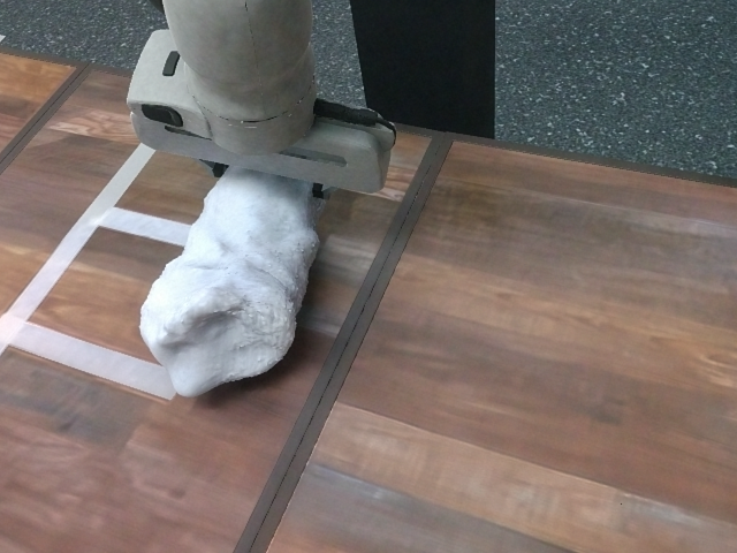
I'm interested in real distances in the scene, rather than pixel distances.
range point (662, 10) to point (37, 509): 190 centimeters
point (37, 509) depth: 61 centimeters
point (382, 351) camera distance: 66 centimeters
more distant: point (708, 112) or point (40, 395): point (708, 112)
